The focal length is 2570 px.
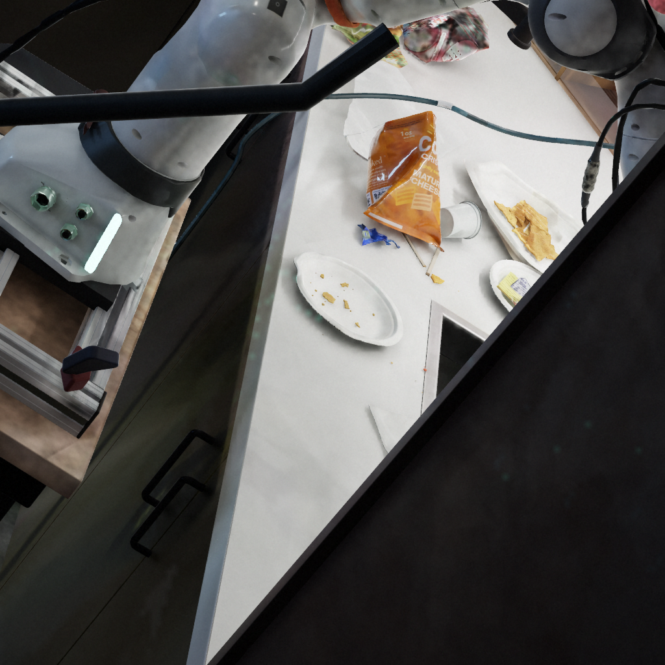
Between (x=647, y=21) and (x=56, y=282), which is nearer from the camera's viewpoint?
(x=647, y=21)

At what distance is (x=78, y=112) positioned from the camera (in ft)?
7.053

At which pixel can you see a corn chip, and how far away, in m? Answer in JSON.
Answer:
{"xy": [536, 245], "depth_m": 3.344}

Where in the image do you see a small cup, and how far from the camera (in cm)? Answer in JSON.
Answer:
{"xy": [454, 217], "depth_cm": 319.5}

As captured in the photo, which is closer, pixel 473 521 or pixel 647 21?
pixel 473 521

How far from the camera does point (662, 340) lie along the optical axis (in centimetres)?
179.7

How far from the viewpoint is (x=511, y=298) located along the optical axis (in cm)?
316.9

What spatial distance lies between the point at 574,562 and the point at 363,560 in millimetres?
423

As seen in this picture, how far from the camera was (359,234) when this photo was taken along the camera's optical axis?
309.4 centimetres

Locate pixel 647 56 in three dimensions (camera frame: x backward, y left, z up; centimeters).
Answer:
(-245.7, -30.1, 26.4)

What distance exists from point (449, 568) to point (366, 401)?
0.902m

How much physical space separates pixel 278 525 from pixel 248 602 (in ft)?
0.456

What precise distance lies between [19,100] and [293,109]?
9.32 inches

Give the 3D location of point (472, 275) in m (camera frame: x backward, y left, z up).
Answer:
(-3.192, -0.174, 0.071)

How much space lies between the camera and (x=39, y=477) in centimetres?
249.3

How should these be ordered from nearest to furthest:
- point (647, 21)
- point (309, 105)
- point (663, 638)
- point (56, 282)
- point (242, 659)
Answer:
1. point (663, 638)
2. point (309, 105)
3. point (242, 659)
4. point (647, 21)
5. point (56, 282)

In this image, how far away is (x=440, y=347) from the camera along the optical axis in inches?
121.89

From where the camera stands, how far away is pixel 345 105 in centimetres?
333.0

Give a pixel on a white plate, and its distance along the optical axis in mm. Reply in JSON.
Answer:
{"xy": [382, 332], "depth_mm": 2939}

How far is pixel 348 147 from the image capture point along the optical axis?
3.248m

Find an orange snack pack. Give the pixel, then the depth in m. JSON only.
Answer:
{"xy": [404, 180], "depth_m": 3.109}
